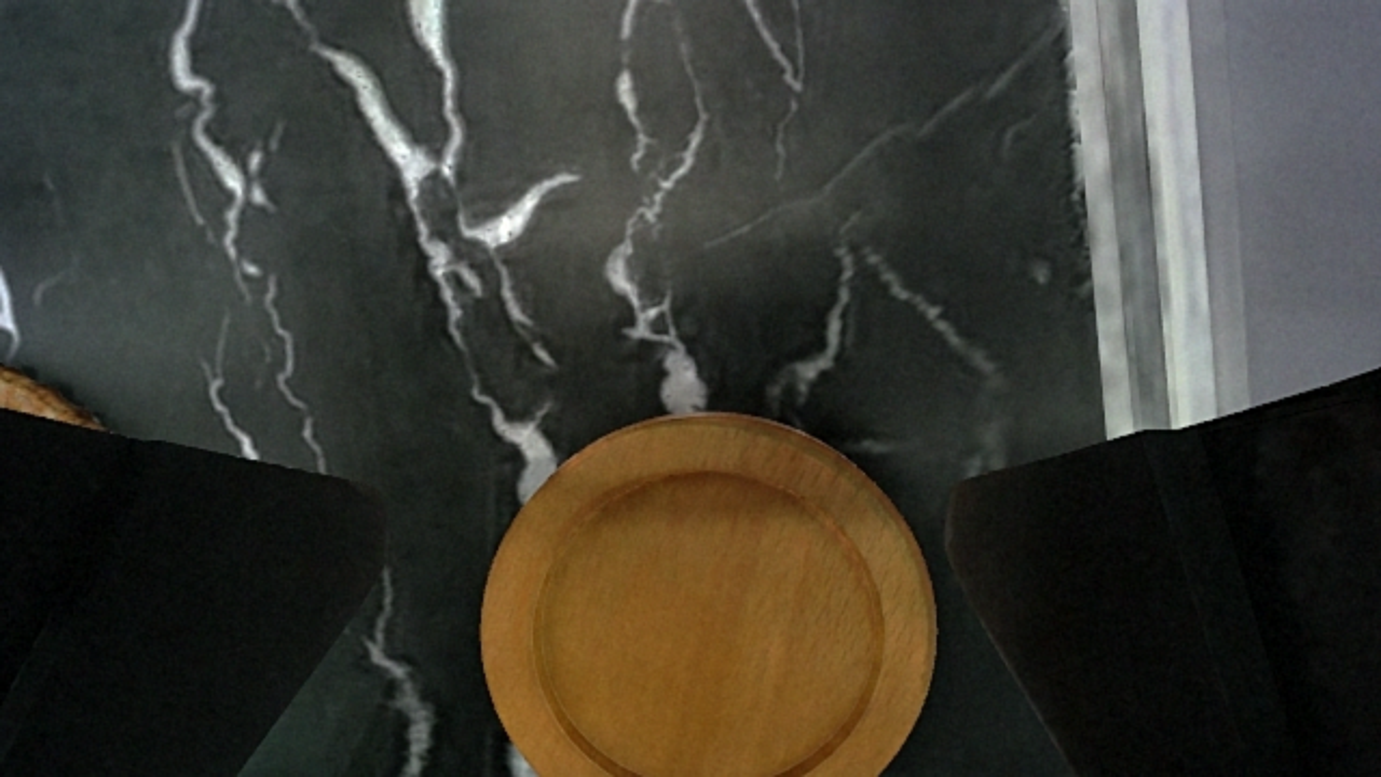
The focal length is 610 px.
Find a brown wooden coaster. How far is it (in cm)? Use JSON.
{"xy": [646, 560], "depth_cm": 12.1}
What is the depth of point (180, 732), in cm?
6.2
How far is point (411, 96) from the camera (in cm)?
11.5
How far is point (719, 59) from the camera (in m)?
0.115
